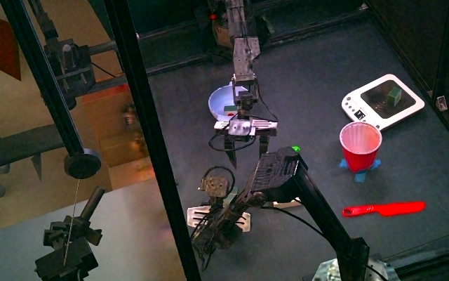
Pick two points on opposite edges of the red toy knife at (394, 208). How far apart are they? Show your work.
Actual size ~ 19.6 cm
Edges: (342, 214), (424, 206)
Apparent size = sqrt((424 - 342)**2 + (214 - 206)**2) = 82 px
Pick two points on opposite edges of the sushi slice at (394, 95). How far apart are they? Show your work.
Actual size ~ 5.0 cm
Edges: (389, 105), (398, 88)
Apparent size = sqrt((398 - 389)**2 + (105 - 88)**2) = 19 px
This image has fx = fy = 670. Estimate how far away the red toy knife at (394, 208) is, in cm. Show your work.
Depth = focal length * actual size / apparent size = 670 * 19.6 / 82 = 160.1 cm
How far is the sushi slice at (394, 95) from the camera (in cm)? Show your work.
Depth = focal length * actual size / apparent size = 670 * 5.0 / 19 = 176.3 cm
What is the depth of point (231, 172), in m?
1.501
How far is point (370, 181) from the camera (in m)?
1.671
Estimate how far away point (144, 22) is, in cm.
209.9
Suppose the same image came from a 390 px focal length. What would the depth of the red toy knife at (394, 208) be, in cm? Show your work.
Depth = focal length * actual size / apparent size = 390 * 19.6 / 82 = 93.2 cm
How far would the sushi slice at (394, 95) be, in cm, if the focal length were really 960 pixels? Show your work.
Depth = focal length * actual size / apparent size = 960 * 5.0 / 19 = 252.6 cm
